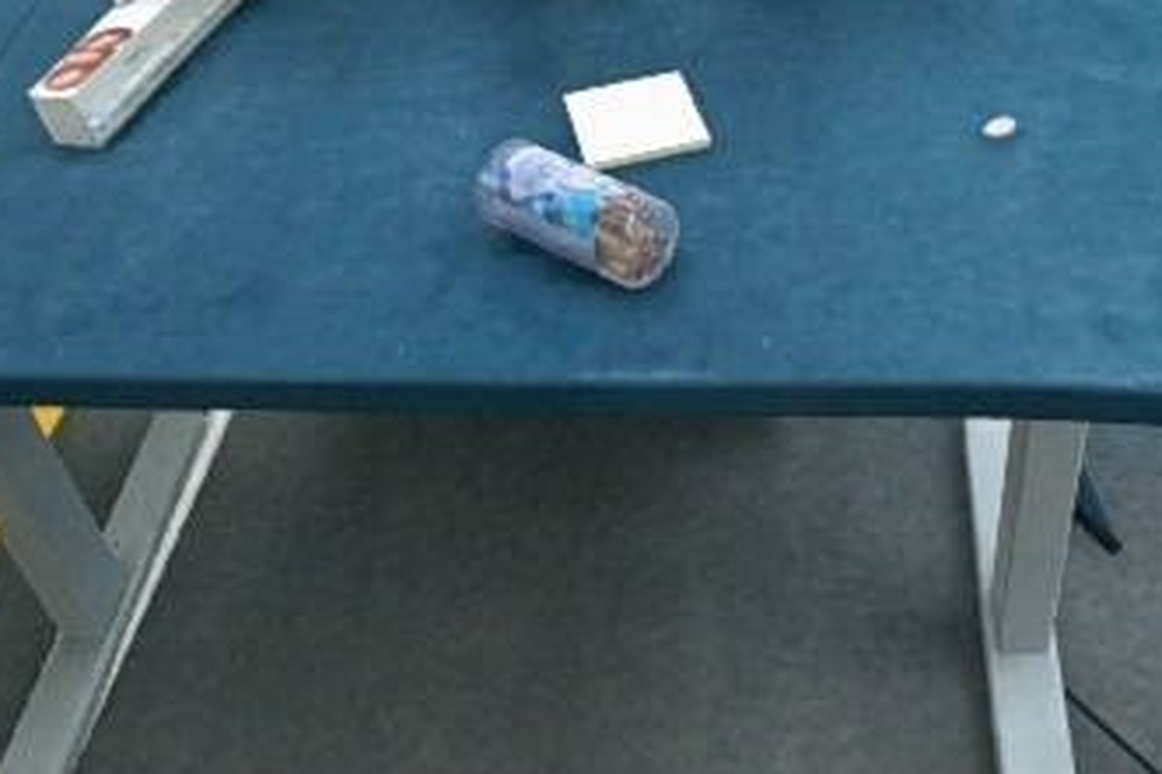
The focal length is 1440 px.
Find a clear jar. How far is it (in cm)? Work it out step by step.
Position in the image: (638, 229)
Opposite edges: (497, 175), (671, 256)
Size in pixels = √((671 - 497)² + (256 - 175)²) = 192 px
Real size ≈ 11.0 cm
Distance from the camera = focal length · real size / size in pixels = 1440 · 11.0 / 192 = 82.5 cm
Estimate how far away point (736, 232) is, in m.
0.83
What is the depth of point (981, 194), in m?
0.83
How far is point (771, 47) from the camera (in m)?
0.97
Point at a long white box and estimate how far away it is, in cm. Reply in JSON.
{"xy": [71, 85], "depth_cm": 94.0}
